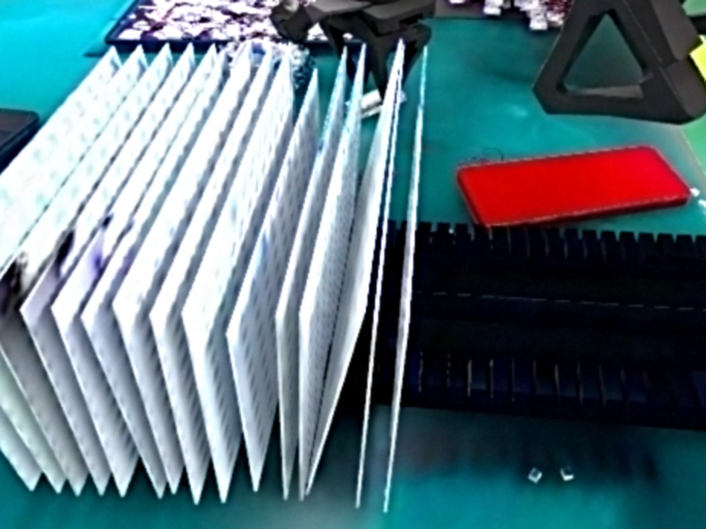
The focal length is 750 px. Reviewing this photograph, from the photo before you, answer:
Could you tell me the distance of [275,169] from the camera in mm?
464

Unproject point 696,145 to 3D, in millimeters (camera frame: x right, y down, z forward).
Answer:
(1020, -355, 2211)

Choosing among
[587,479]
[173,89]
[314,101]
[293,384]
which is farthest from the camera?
[314,101]

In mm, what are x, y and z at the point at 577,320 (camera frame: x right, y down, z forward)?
(141, 35, 476)

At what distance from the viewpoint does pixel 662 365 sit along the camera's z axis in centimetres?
45.4

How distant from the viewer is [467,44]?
2.705ft

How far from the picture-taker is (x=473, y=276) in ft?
1.707

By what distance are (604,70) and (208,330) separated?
0.586m

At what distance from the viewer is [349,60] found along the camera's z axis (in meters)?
0.714

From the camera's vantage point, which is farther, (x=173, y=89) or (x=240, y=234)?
(x=173, y=89)

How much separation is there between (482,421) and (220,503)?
6.00 inches

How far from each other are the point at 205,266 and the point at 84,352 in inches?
2.67

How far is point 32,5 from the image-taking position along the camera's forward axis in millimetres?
966

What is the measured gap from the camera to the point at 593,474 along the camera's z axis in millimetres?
407

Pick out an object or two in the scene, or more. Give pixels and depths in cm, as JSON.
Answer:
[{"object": "red rectangular slab", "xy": [490, 205], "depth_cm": 57.1}]

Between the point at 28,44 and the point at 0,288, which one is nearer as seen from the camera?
the point at 0,288

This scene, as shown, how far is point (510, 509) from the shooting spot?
1.289ft

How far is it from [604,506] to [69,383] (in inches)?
10.74
